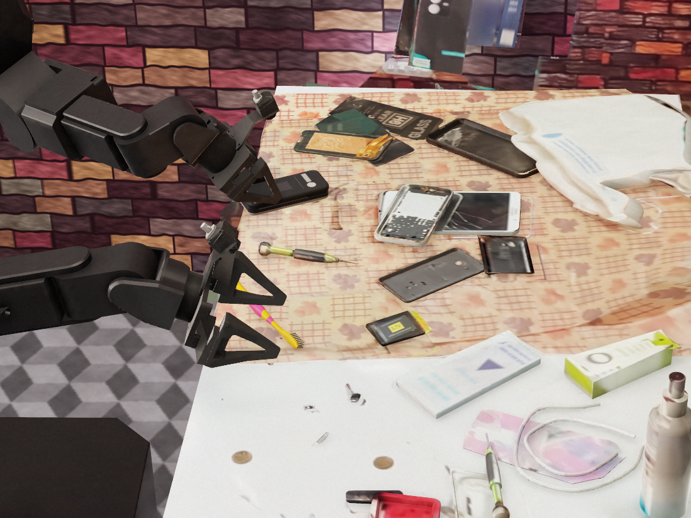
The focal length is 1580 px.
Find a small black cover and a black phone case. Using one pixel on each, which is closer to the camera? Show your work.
Small black cover: at (502, 255), depth ~ 207.6 cm
Black phone case: at (487, 149), depth ~ 231.4 cm
Compare the depths: 207.6 < 231.4
Closer: small black cover
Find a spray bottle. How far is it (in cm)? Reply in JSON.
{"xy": [669, 464], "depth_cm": 160.1}
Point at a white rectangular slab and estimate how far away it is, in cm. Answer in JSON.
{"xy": [435, 379], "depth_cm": 184.0}
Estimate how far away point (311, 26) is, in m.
2.982
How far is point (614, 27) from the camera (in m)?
2.921
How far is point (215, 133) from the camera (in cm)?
206.8
